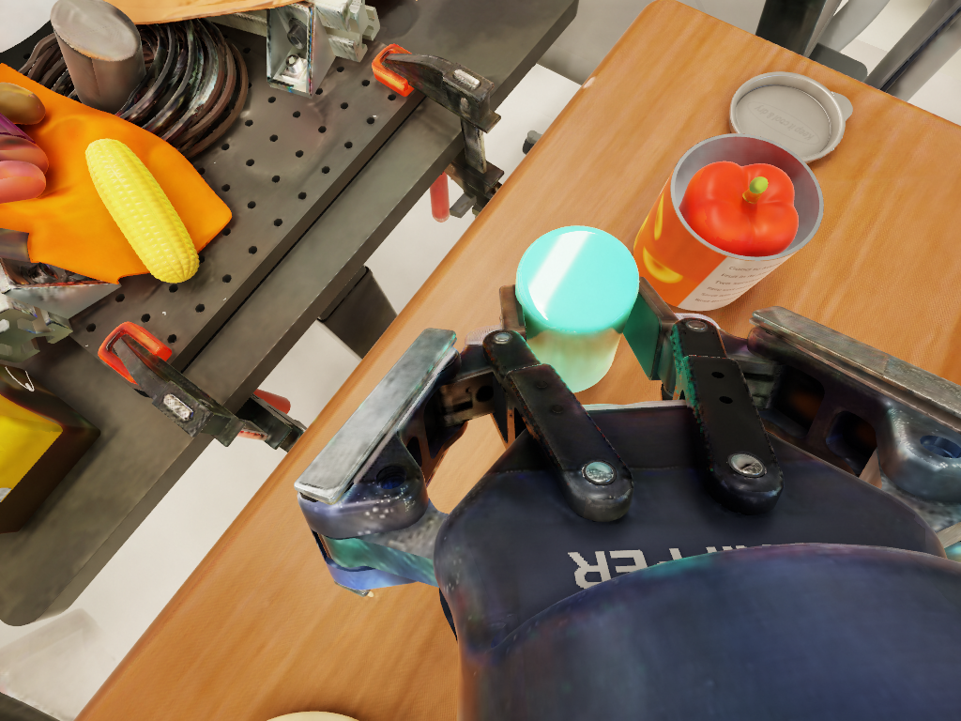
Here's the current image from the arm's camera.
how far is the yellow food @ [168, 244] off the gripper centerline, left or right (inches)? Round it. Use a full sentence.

With respect to the gripper tips, the lateral displacement of the yellow food @ [168, 244] is 9 inches left.

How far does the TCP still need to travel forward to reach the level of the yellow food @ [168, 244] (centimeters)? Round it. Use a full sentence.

Along the gripper's pointing direction, the yellow food @ [168, 244] lies ahead of the fingertips by 11 centimeters.

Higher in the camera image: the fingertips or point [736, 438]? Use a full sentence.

In the camera image, the fingertips appear higher than point [736, 438].

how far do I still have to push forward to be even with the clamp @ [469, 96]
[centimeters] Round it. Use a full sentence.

Along where the gripper points, the separation between its tips and the clamp @ [469, 96] is 18 centimeters.

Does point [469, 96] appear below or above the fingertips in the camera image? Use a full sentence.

In the camera image, point [469, 96] is above the fingertips.

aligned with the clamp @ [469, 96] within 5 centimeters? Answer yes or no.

no

